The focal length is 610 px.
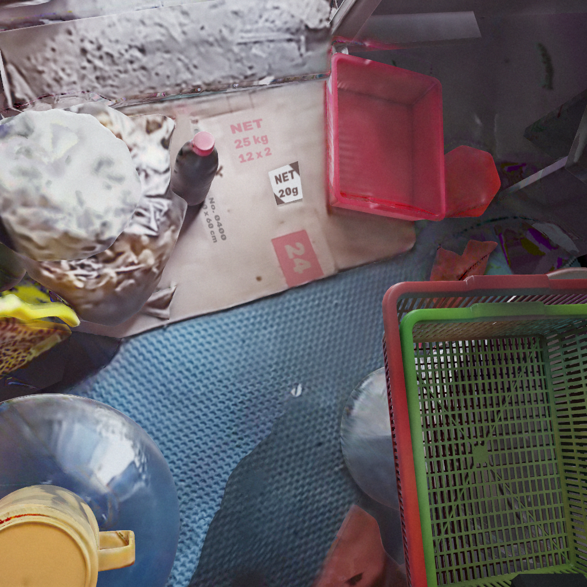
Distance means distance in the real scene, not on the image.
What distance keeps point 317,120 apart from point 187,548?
79.0 cm

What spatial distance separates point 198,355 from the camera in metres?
1.008

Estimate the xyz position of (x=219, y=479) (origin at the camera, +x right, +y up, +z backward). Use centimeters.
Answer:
(-11.8, -29.8, -98.0)

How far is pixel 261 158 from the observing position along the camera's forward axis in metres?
1.114

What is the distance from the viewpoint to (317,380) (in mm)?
1072

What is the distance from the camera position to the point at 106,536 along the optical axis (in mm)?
509

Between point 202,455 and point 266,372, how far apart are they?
17.2 cm

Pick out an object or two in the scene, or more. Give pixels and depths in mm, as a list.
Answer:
- green plastic basket (517, 312): 599 mm
- red plastic basket (383, 165): 1203 mm

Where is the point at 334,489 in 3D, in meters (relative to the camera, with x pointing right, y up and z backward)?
(0.070, -0.334, -1.043)

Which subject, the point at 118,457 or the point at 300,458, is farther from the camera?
the point at 300,458

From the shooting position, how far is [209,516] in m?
0.963

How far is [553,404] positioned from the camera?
682 mm

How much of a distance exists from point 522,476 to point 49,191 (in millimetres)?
657

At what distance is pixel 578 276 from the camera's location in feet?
2.697

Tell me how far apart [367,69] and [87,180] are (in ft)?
1.989

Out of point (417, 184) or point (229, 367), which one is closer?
point (229, 367)

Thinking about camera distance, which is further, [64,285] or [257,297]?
[257,297]

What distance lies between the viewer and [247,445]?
1.006 m
